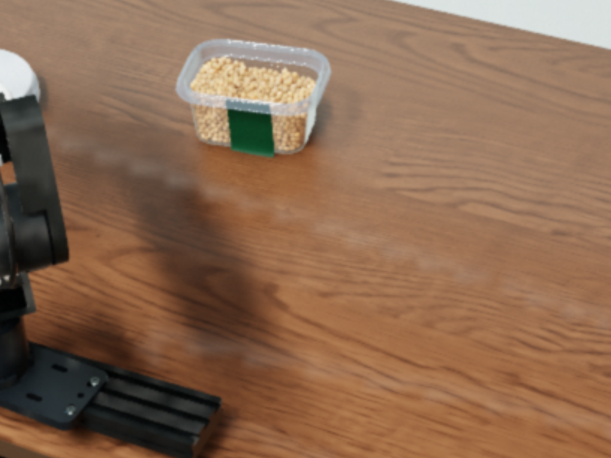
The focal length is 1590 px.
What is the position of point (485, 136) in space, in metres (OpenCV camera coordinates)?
(0.195, -0.099, 1.727)

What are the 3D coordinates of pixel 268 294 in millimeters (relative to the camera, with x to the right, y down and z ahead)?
(-35, 63, 1536)

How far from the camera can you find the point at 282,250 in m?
1.585

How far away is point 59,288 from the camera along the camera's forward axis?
154.6 centimetres

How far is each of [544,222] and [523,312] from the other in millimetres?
138

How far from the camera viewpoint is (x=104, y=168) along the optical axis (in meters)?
1.693

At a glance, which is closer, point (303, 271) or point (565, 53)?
point (303, 271)

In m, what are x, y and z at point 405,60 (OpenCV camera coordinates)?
(0.114, -0.194, 1.843)

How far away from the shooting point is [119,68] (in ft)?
6.036

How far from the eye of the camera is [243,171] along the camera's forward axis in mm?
1686

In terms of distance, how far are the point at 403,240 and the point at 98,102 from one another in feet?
1.353

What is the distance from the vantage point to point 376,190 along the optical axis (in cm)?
165.7

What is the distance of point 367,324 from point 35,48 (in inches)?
24.03

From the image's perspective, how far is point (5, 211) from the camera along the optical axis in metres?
1.049

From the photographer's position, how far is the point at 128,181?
5.494ft

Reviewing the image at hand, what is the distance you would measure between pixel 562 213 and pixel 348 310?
26.3 cm

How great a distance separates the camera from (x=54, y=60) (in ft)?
6.082

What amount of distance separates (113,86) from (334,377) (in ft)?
1.745

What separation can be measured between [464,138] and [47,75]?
0.488 metres
